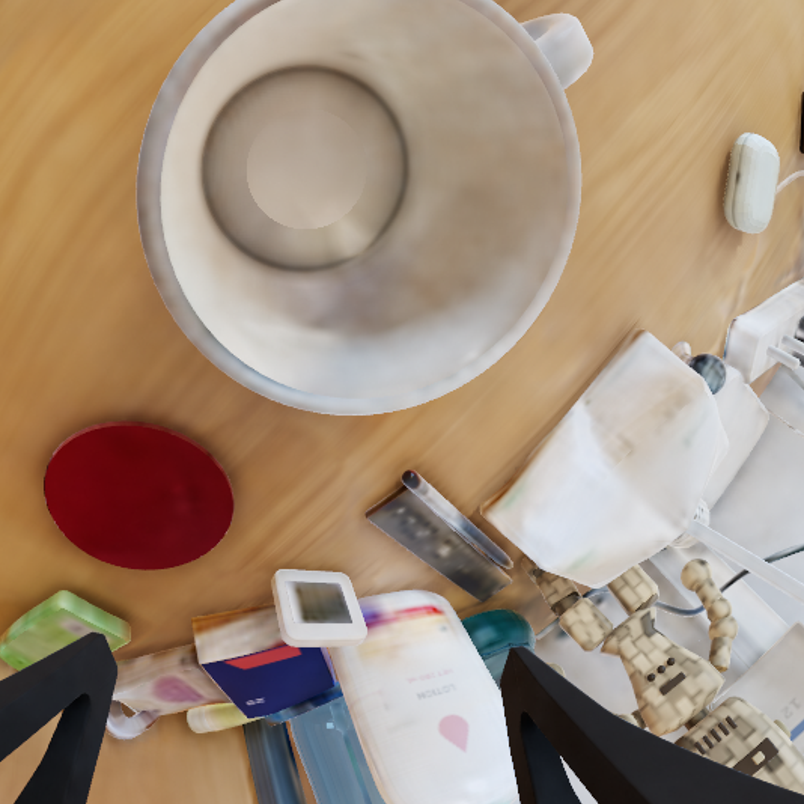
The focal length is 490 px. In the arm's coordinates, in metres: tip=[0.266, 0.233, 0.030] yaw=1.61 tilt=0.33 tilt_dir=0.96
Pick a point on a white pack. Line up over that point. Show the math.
White pack: pixel (631, 479)
Spot straight below the gripper: (246, 412)
Error right in the image ≈ 0.169 m
Error up in the image ≈ -0.043 m
Image right, in the arm's axes = (cos(yaw), sin(yaw)) = (cos(1.61), sin(1.61)) = (-0.039, 0.999)
Image up, in the arm's axes = (-sin(yaw), cos(yaw)) = (-0.999, -0.039)
Move = error right × image right + error up × image up = 0.169 × (-0.039, 0.999) + (-0.043) × (-0.999, -0.039) = (0.036, 0.171) m
Goal = tip + move = (0.266, 0.233) + (0.036, 0.171) = (0.302, 0.404) m
Length of the move = √(0.036² + 0.171²) = 0.175 m
Lined up before moving (within 0.02 m)? 0.175 ≥ 0.02, so no
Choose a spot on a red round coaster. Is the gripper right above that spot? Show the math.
Red round coaster: pixel (164, 475)
Spot straight below the gripper: (246, 412)
Error right in the image ≈ -0.037 m
Error up in the image ≈ -0.024 m
Image right, in the arm's axes = (cos(yaw), sin(yaw)) = (cos(1.61), sin(1.61)) = (-0.039, 0.999)
Image up, in the arm's axes = (-sin(yaw), cos(yaw)) = (-0.999, -0.039)
Move = error right × image right + error up × image up = -0.037 × (-0.039, 0.999) + (-0.024) × (-0.999, -0.039) = (0.025, -0.036) m
Goal = tip + move = (0.266, 0.233) + (0.025, -0.036) = (0.291, 0.197) m
Length of the move = √(0.025² + (-0.036)²) = 0.044 m
Lined up (within 0.02 m)? 0.044 ≥ 0.02, so no
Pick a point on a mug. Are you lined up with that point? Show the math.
Mug: pixel (339, 130)
Spot straight below the gripper: (246, 412)
Error right in the image ≈ 0.037 m
Error up in the image ≈ 0.103 m
Image right, in the arm's axes = (cos(yaw), sin(yaw)) = (cos(1.61), sin(1.61)) = (-0.039, 0.999)
Image up, in the arm's axes = (-sin(yaw), cos(yaw)) = (-0.999, -0.039)
Move = error right × image right + error up × image up = 0.037 × (-0.039, 0.999) + 0.103 × (-0.999, -0.039) = (-0.104, 0.033) m
Goal = tip + move = (0.266, 0.233) + (-0.104, 0.033) = (0.162, 0.266) m
Length of the move = √((-0.104)² + 0.033²) = 0.109 m
Lined up (within 0.02 m)? 0.109 ≥ 0.02, so no
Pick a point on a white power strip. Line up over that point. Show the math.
White power strip: pixel (774, 322)
Spot straight below the gripper: (246, 412)
Error right in the image ≈ 0.330 m
Error up in the image ≈ 0.013 m
Image right, in the arm's axes = (cos(yaw), sin(yaw)) = (cos(1.61), sin(1.61)) = (-0.039, 0.999)
Image up, in the arm's axes = (-sin(yaw), cos(yaw)) = (-0.999, -0.039)
Move = error right × image right + error up × image up = 0.330 × (-0.039, 0.999) + 0.013 × (-0.999, -0.039) = (-0.026, 0.329) m
Goal = tip + move = (0.266, 0.233) + (-0.026, 0.329) = (0.240, 0.562) m
Length of the move = √((-0.026)² + 0.329²) = 0.330 m
Lined up before moving (within 0.02 m)? 0.330 ≥ 0.02, so no
